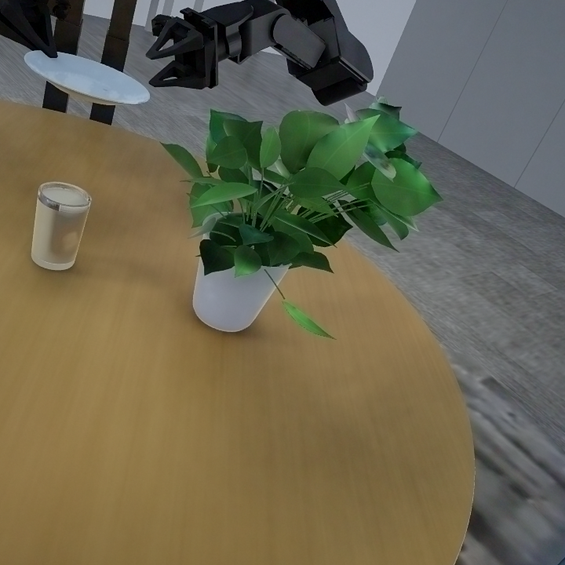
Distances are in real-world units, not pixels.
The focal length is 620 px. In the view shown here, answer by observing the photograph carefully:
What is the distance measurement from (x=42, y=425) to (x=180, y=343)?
187 mm

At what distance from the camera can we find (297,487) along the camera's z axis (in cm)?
55.1

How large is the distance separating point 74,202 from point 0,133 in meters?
0.358

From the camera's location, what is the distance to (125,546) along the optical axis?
0.446m

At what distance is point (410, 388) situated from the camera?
2.460 ft

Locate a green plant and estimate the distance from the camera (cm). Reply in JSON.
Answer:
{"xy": [330, 158], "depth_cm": 60.6}

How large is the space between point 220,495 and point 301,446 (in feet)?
0.362

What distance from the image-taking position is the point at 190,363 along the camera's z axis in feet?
2.112

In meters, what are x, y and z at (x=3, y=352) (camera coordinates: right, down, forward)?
(-0.255, 0.064, 0.564)

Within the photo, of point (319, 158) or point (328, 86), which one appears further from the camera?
point (328, 86)

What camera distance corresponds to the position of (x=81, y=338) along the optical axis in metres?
0.617

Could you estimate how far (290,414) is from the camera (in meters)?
0.631

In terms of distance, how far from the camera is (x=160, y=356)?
0.637 meters

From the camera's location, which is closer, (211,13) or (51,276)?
(51,276)

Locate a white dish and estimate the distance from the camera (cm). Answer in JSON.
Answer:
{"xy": [69, 78], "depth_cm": 79.8}

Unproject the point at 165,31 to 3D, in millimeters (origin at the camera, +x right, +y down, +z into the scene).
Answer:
(-166, -357, 879)

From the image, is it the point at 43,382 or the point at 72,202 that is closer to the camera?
the point at 43,382

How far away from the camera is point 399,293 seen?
3.165ft

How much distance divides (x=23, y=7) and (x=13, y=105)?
11.20 inches
